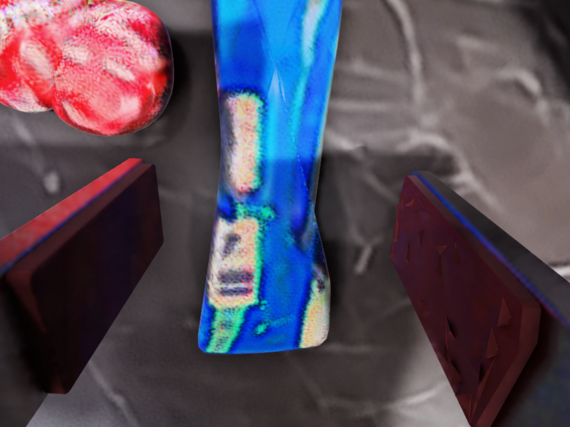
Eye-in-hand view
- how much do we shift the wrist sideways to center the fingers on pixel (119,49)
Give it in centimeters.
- Left by 4.1 cm
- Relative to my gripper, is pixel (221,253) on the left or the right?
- Left
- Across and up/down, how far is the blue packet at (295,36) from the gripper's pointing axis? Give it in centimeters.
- Right by 0.4 cm and up by 3.8 cm
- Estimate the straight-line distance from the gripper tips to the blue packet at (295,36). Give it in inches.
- Around 1.8 in
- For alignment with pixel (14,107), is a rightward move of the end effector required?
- No
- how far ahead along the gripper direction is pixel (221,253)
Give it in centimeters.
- Around 0.9 cm
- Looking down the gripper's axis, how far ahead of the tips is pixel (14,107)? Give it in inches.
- Around 0.7 in
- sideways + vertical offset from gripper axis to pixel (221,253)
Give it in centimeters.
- Left by 1.5 cm and down by 1.9 cm
